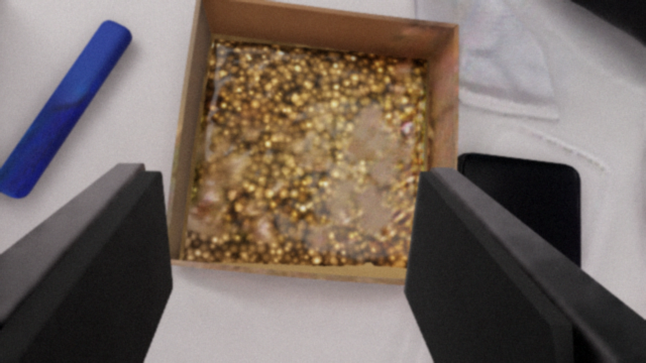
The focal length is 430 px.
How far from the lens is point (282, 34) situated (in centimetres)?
26.6

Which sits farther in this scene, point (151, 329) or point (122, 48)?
point (122, 48)

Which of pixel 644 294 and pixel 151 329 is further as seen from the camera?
pixel 644 294

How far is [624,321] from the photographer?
0.124ft

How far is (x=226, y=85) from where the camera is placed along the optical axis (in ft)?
0.853

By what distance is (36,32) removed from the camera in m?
0.265

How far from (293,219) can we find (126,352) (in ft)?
0.645

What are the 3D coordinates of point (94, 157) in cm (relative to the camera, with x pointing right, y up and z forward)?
(-13.4, 1.4, 25.3)

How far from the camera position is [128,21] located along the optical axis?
0.893 ft

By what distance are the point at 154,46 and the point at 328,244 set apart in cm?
16.3

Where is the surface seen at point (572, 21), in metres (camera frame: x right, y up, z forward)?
(0.174, 0.112, 0.302)

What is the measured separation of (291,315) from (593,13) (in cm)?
28.3

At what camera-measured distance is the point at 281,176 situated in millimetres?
253

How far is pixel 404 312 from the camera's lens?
0.251 m

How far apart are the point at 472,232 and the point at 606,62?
1.033ft

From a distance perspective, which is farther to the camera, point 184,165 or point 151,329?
point 184,165

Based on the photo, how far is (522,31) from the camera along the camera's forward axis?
29.2cm

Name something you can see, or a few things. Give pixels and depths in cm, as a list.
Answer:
- gold rivets (344, 122): 26.4 cm
- blue bar (117, 41): 25.5 cm
